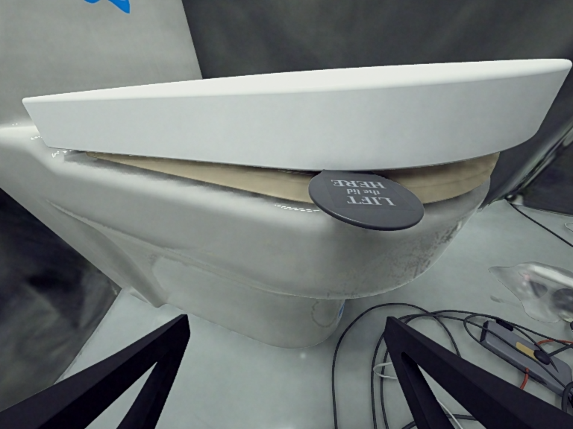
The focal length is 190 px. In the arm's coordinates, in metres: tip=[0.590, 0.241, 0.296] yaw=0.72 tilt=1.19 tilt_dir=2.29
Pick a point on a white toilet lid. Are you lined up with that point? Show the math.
White toilet lid: at (362, 109)
Spot straight below the gripper: (287, 417)
Offset right in the picture ≈ 0.033 m
Offset up in the picture ≈ 0.050 m
Picture right, in the arm's axes = (cos(yaw), sin(yaw)) = (cos(0.72), sin(0.72)) = (0.752, 0.659)
Picture up, in the arm's axes = (-sin(yaw), cos(yaw)) = (-0.659, 0.752)
Move = offset right × picture right + offset up × picture up = 0.033 × (0.752, 0.659) + 0.050 × (-0.659, 0.752) = (-0.008, 0.059) m
Goal = tip + move = (0.590, 0.241) + (-0.008, 0.059) = (0.582, 0.300) m
Length of the move = √((-0.008)² + 0.059²) = 0.060 m
Lined up (within 0.02 m)? 0.060 ≥ 0.02, so no
